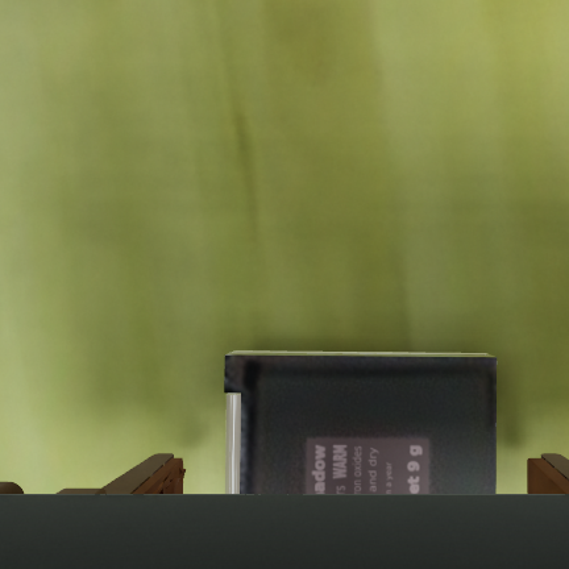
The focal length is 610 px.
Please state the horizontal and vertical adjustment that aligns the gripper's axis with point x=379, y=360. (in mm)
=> Go 5 mm to the right and 25 mm up.
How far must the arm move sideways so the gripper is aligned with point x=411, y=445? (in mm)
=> Probably 13 mm to the right.
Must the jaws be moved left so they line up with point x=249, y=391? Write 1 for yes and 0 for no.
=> 1
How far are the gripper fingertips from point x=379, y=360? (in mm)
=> Close to 29 mm.
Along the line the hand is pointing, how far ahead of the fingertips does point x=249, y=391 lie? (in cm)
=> About 1.4 cm.
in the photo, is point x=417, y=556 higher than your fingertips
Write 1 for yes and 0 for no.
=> 0.
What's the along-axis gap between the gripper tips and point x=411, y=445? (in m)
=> 0.014 m more.
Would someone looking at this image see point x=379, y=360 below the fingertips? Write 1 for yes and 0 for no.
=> 0.
